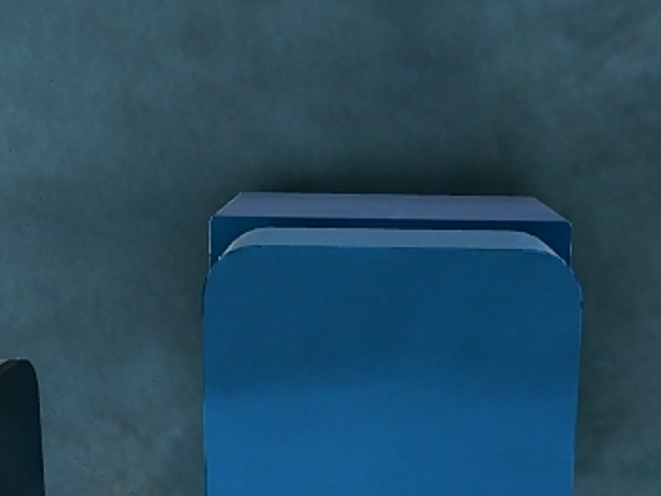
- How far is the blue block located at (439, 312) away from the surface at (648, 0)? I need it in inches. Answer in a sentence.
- Going straight from the blue block located at (439, 312) to the surface at (648, 0) covers 3.5in.
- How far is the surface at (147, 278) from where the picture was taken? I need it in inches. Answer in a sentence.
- Seen from the camera, the surface at (147, 278) lies at a depth of 8.3in.
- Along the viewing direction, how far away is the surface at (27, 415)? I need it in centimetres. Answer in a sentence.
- Measured from the camera, the surface at (27, 415) is 11.3cm away.
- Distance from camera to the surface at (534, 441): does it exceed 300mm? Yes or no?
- no
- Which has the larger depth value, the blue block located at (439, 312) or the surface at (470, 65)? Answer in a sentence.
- Seen from the camera, of the blue block located at (439, 312) and the surface at (470, 65) the further one is the surface at (470, 65).
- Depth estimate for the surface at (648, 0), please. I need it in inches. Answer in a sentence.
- The distance from the camera to the surface at (648, 0) is 7.8in.
